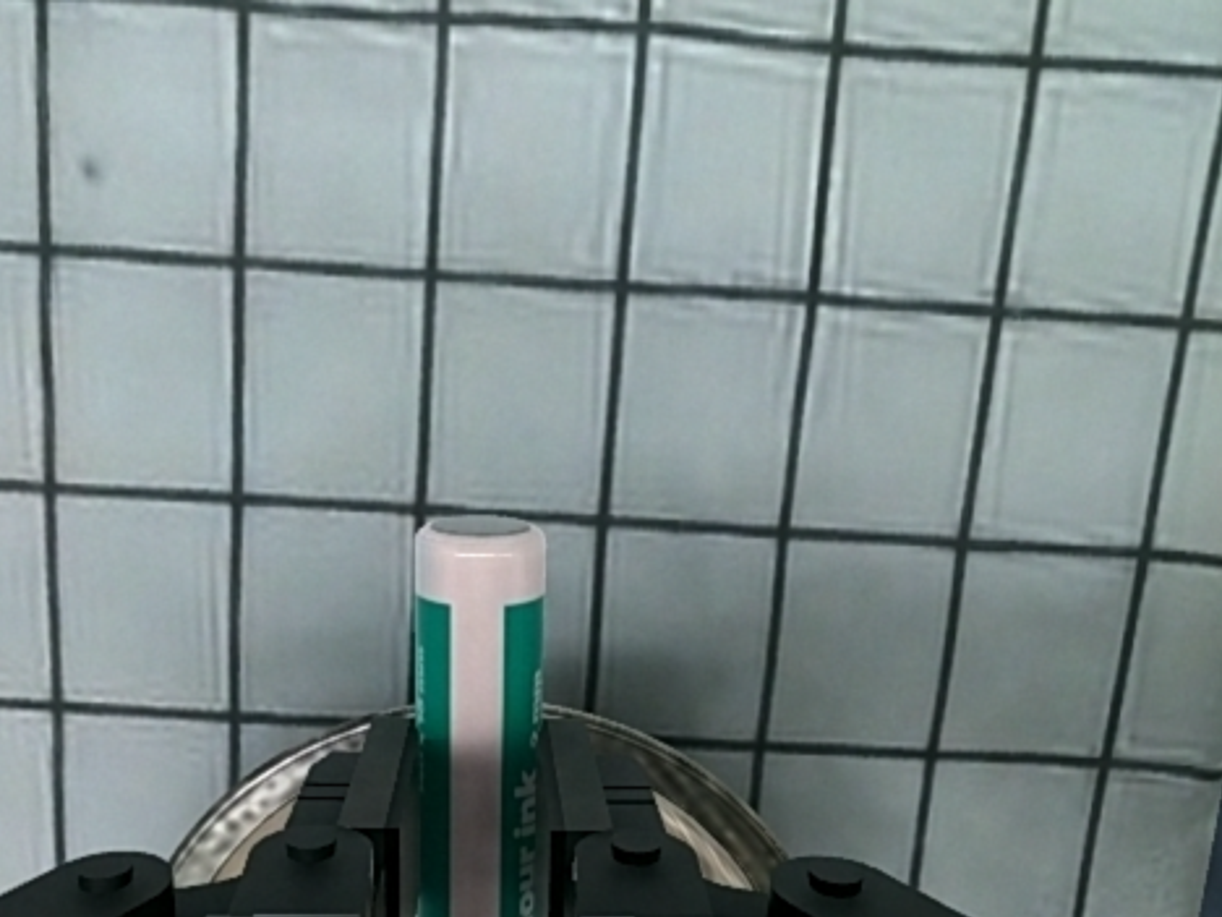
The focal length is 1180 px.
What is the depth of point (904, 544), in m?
0.250
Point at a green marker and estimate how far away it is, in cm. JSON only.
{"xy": [476, 748], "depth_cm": 14.5}
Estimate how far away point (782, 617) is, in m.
0.251
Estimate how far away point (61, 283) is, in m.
0.235
